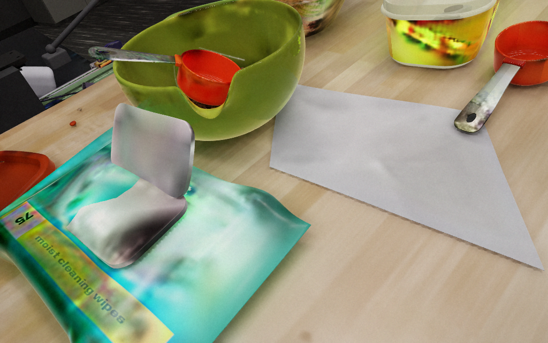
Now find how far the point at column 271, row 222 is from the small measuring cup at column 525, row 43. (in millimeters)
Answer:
approximately 321 mm
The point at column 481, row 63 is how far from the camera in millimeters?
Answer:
approximately 406 mm
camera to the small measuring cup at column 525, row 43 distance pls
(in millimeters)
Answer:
approximately 381 mm
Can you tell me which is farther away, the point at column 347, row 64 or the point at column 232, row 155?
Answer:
the point at column 347, row 64
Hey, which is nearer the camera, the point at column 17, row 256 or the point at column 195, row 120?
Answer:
the point at column 17, row 256
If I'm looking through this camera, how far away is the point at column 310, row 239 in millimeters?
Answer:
approximately 281 mm
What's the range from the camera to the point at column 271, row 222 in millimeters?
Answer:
approximately 260 mm
